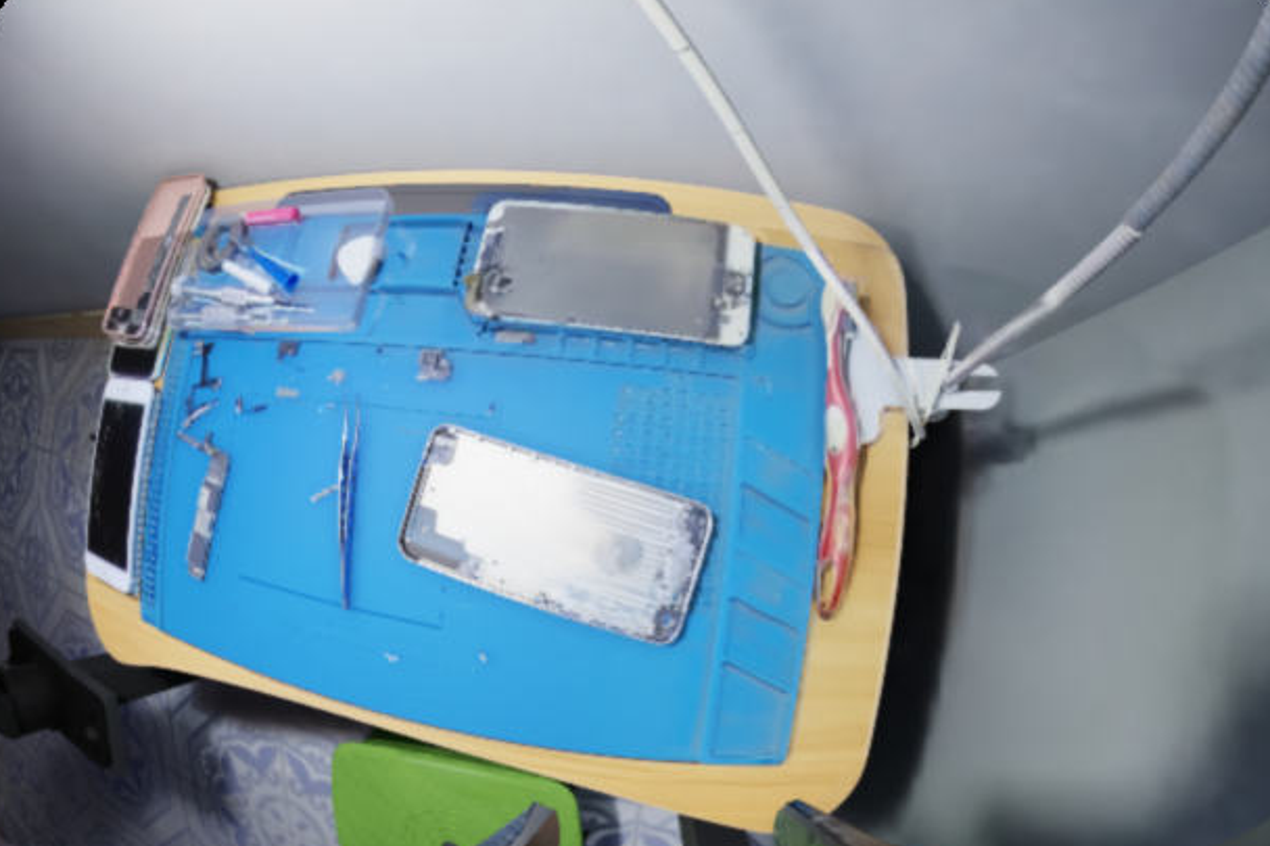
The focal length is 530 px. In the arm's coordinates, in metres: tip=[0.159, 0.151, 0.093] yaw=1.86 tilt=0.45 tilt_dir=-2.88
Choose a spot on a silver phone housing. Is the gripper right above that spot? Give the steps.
Silver phone housing: at (596, 569)
Where the gripper would land: (644, 632)
Offset right in the image ≈ -0.025 m
Offset up in the image ≈ 0.034 m
Image right, in the arm's axes = (cos(yaw), sin(yaw)) = (cos(1.86), sin(1.86)) = (-0.285, 0.958)
Image up, in the arm's axes = (-sin(yaw), cos(yaw)) = (-0.958, -0.285)
Move = offset right × image right + offset up × image up = -0.025 × (-0.285, 0.958) + 0.034 × (-0.958, -0.285) = (-0.025, -0.034) m
Goal = tip + move = (0.159, 0.151) + (-0.025, -0.034) = (0.134, 0.117) m
Distance to move = √((-0.025)² + (-0.034)²) = 0.042 m
Lined up (within 0.02 m)? 0.042 ≥ 0.02, so no
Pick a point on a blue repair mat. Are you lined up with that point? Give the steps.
Blue repair mat: at (723, 652)
Where the gripper would land: (644, 632)
Offset right in the image ≈ 0.041 m
Offset up in the image ≈ -0.011 m
Image right, in the arm's axes = (cos(yaw), sin(yaw)) = (cos(1.86), sin(1.86)) = (-0.285, 0.958)
Image up, in the arm's axes = (-sin(yaw), cos(yaw)) = (-0.958, -0.285)
Move = offset right × image right + offset up × image up = 0.041 × (-0.285, 0.958) + (-0.011) × (-0.958, -0.285) = (-0.001, 0.042) m
Goal = tip + move = (0.159, 0.151) + (-0.001, 0.042) = (0.158, 0.193) m
Distance to move = √((-0.001)² + 0.042²) = 0.042 m
Lined up (within 0.02 m)? 0.042 ≥ 0.02, so no
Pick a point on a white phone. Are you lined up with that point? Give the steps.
White phone: at (109, 546)
Where the gripper would land: (644, 632)
Offset right in the image ≈ -0.394 m
Offset up in the image ≈ 0.018 m
Image right, in the arm's axes = (cos(yaw), sin(yaw)) = (cos(1.86), sin(1.86)) = (-0.285, 0.958)
Image up, in the arm's axes = (-sin(yaw), cos(yaw)) = (-0.958, -0.285)
Move = offset right × image right + offset up × image up = -0.394 × (-0.285, 0.958) + 0.018 × (-0.958, -0.285) = (0.095, -0.383) m
Goal = tip + move = (0.159, 0.151) + (0.095, -0.383) = (0.254, -0.232) m
Distance to move = √(0.095² + (-0.383)²) = 0.395 m
Lined up (within 0.02 m)? 0.395 ≥ 0.02, so no
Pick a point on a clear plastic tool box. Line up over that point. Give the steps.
Clear plastic tool box: at (349, 212)
Where the gripper would land: (644, 632)
Offset right in the image ≈ -0.190 m
Offset up in the image ≈ 0.248 m
Image right, in the arm's axes = (cos(yaw), sin(yaw)) = (cos(1.86), sin(1.86)) = (-0.285, 0.958)
Image up, in the arm's axes = (-sin(yaw), cos(yaw)) = (-0.958, -0.285)
Move = offset right × image right + offset up × image up = -0.190 × (-0.285, 0.958) + 0.248 × (-0.958, -0.285) = (-0.183, -0.253) m
Goal = tip + move = (0.159, 0.151) + (-0.183, -0.253) = (-0.024, -0.102) m
Distance to move = √((-0.183)² + (-0.253)²) = 0.312 m
Lined up already (within 0.02 m)? 0.312 ≥ 0.02, so no
